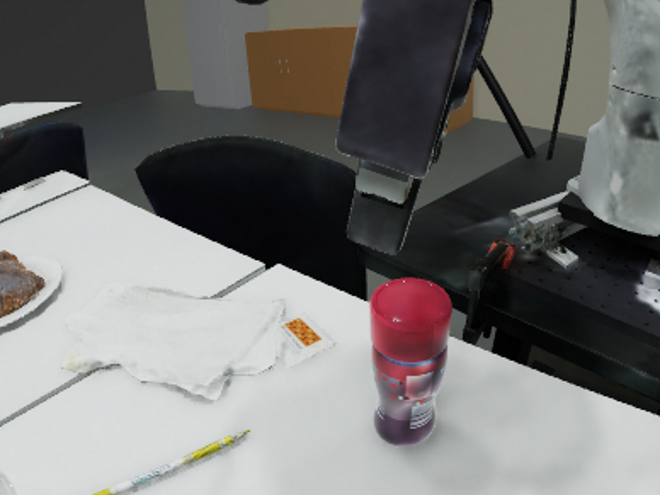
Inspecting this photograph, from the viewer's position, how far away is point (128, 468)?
0.294 metres

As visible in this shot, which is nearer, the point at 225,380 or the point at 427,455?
the point at 427,455

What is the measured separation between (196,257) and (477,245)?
360 millimetres

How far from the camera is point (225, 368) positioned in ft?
1.260

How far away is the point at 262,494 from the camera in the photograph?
281 millimetres

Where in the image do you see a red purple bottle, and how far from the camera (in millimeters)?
(398, 381), 273 millimeters

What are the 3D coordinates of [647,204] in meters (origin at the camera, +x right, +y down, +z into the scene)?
(0.329, -0.040, 0.392)

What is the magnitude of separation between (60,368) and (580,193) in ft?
1.973

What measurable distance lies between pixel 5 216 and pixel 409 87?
0.901 meters

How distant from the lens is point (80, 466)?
0.955 feet

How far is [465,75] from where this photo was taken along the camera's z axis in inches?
5.40

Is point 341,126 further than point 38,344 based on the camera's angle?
No

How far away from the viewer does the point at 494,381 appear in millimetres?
359

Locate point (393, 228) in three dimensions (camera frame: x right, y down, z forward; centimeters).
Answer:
(2.3, -0.7, 16.4)

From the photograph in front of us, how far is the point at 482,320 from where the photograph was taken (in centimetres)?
46.2

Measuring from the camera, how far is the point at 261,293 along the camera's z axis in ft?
1.631

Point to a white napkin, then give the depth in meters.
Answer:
(191, 347), 0.414 meters

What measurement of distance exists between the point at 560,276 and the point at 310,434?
0.318m

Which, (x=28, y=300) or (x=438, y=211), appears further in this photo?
(x=438, y=211)
